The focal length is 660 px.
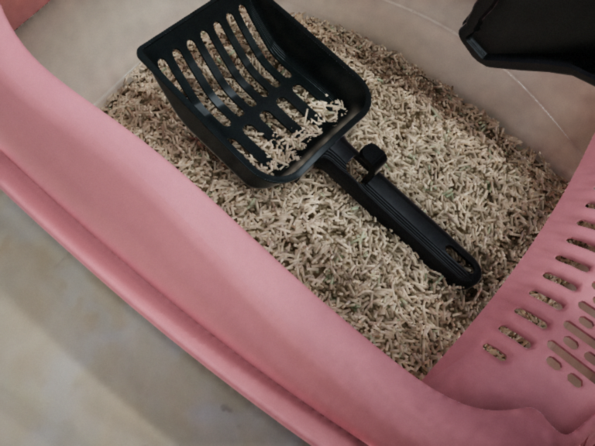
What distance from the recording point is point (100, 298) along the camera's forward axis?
36.9 centimetres

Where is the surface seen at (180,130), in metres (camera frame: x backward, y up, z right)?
(-0.400, 0.056, -0.071)

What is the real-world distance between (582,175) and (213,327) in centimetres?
20.2

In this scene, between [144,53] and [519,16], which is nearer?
[519,16]

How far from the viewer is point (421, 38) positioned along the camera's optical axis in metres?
0.44

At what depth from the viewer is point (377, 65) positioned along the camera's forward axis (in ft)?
1.47

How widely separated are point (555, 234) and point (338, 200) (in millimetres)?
122

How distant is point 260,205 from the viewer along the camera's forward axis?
14.73 inches

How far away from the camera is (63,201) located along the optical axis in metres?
0.28

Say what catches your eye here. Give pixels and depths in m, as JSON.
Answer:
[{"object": "black litter scoop", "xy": [382, 204], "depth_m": 0.374}]

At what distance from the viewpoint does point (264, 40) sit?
1.386ft

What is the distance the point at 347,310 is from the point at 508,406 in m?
0.10

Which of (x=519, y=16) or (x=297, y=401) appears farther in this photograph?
(x=297, y=401)

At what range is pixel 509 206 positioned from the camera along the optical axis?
40.0cm

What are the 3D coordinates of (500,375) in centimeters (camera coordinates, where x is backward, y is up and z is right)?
(-26.9, -6.2, 8.2)

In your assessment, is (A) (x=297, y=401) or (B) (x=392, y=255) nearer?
(A) (x=297, y=401)

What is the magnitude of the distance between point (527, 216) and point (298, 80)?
0.17 m

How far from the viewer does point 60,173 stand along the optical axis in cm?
26.6
